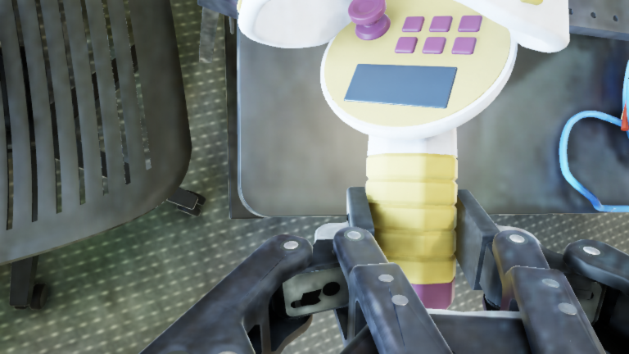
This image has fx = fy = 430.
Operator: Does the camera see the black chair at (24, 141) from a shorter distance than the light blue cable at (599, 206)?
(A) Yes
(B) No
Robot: B
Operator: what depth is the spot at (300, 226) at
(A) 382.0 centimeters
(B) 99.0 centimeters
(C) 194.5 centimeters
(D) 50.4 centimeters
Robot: B
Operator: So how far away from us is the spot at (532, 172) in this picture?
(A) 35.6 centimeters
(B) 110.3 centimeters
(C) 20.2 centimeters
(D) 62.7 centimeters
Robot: A
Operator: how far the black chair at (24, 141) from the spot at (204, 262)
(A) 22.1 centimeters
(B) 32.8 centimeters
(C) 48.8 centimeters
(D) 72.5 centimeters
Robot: C
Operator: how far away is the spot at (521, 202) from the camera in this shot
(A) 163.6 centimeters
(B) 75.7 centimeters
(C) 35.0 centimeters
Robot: C
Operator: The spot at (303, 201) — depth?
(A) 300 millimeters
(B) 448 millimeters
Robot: A
